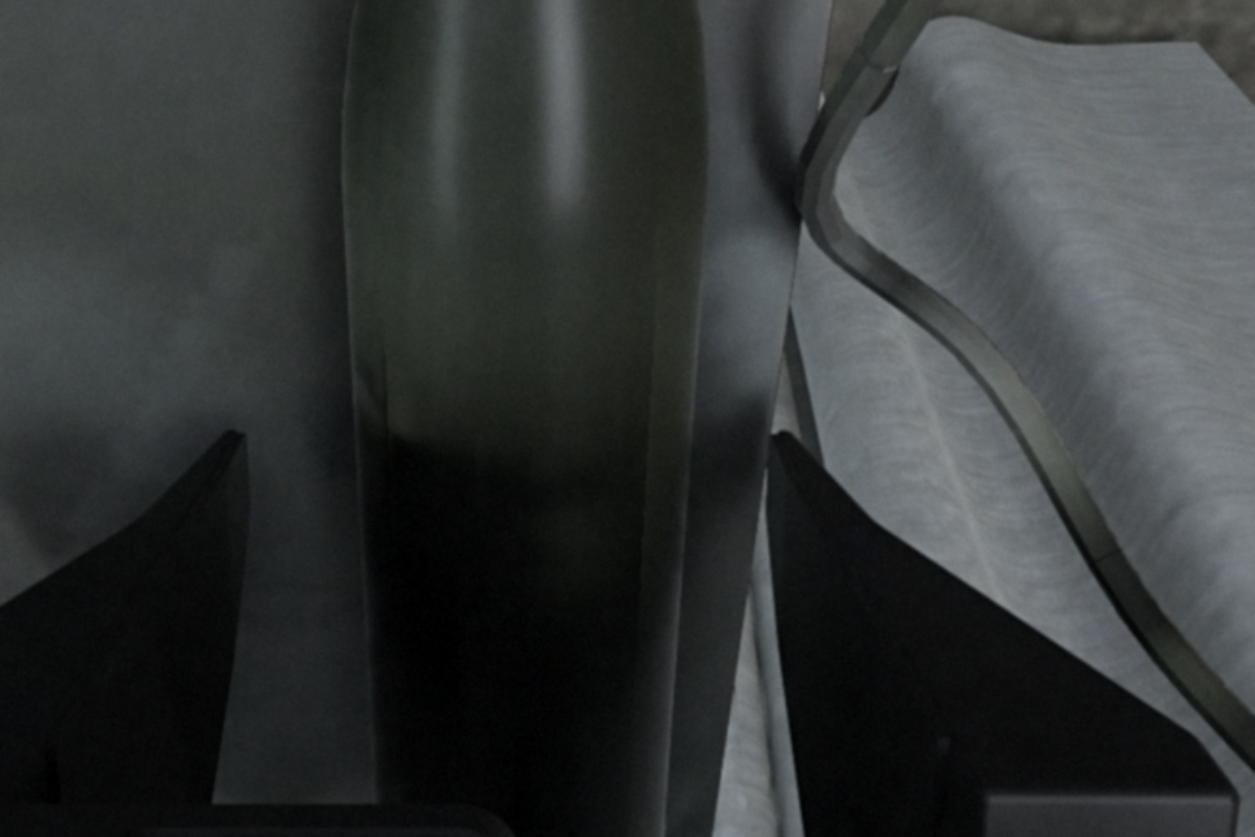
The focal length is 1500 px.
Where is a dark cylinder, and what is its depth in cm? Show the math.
Position in the image: (476, 573)
Edge pixels: (351, 359), (696, 359)
Span in pixels = 696 − 351 = 345 px
Actual span ≈ 3.7 cm
Distance = focal length × actual span ÷ span in pixels = 1500 × 3.7 ÷ 345 = 16.1 cm
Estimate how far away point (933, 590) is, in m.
0.150
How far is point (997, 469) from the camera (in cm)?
81.3
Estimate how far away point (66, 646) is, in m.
0.139
